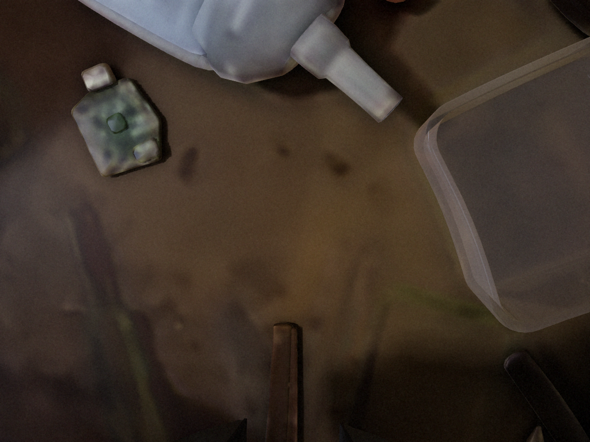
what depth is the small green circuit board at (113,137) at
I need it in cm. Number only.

12.9

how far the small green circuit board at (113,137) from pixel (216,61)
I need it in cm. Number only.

4.2

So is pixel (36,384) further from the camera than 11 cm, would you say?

yes

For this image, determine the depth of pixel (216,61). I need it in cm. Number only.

10.7

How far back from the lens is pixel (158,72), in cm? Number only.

13.0

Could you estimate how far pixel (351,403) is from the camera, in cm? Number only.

14.0

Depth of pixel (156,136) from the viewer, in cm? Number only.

12.9

